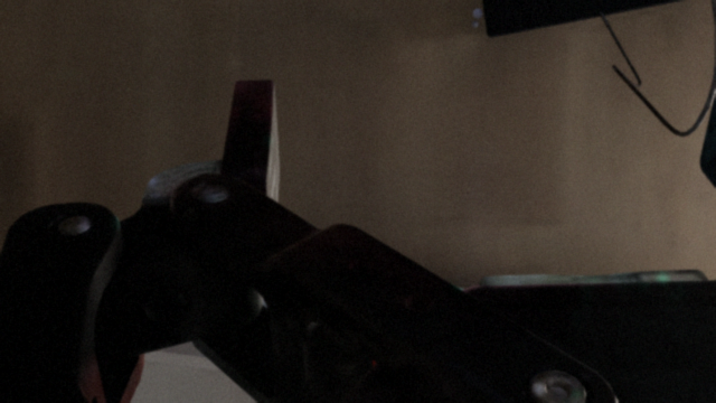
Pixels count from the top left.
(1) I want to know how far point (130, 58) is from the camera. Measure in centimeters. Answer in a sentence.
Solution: Point (130, 58) sits about 138.9 centimetres away.
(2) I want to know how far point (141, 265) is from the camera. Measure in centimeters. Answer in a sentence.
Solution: Point (141, 265) sits about 11.1 centimetres away.
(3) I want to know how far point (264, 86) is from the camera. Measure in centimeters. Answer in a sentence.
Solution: Point (264, 86) sits about 15.0 centimetres away.
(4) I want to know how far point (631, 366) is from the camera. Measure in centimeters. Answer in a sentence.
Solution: Point (631, 366) sits about 9.0 centimetres away.
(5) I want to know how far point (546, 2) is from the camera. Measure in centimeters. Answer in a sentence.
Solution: Point (546, 2) sits about 108.5 centimetres away.
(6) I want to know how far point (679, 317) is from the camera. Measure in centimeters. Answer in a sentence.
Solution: Point (679, 317) sits about 9.7 centimetres away.
